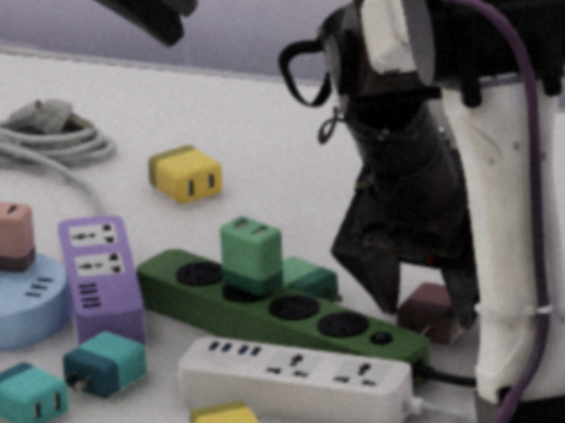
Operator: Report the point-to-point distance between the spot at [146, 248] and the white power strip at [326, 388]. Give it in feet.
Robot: 1.0 ft
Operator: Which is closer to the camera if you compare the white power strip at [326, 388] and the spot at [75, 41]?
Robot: the white power strip at [326, 388]
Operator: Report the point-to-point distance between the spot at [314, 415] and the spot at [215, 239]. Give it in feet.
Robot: 1.0 ft
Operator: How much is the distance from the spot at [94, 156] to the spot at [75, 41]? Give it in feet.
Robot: 0.8 ft
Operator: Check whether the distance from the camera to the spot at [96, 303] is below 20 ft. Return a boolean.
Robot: true
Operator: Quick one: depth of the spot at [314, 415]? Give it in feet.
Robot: 9.5 ft
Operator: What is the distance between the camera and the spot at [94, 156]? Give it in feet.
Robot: 10.8 ft
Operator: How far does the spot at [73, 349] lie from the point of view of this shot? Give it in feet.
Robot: 9.7 ft
